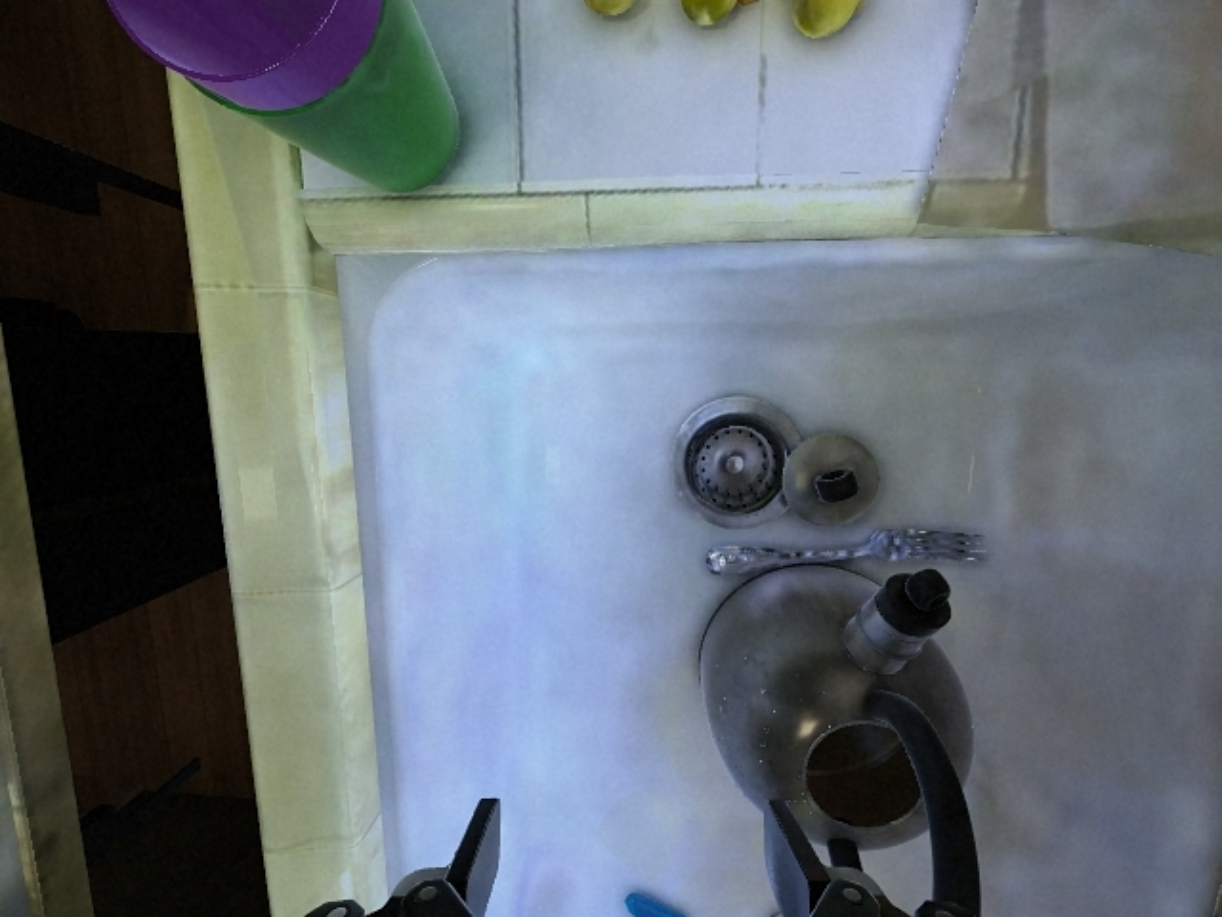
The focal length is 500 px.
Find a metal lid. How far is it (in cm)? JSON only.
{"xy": [846, 478], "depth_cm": 37.1}
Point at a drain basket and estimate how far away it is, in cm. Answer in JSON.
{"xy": [751, 465], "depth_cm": 44.5}
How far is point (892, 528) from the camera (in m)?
0.422
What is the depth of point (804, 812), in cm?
32.6
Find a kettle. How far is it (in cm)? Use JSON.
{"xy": [862, 767], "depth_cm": 43.1}
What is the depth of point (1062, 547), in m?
0.349
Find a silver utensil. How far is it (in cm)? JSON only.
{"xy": [724, 562], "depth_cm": 43.8}
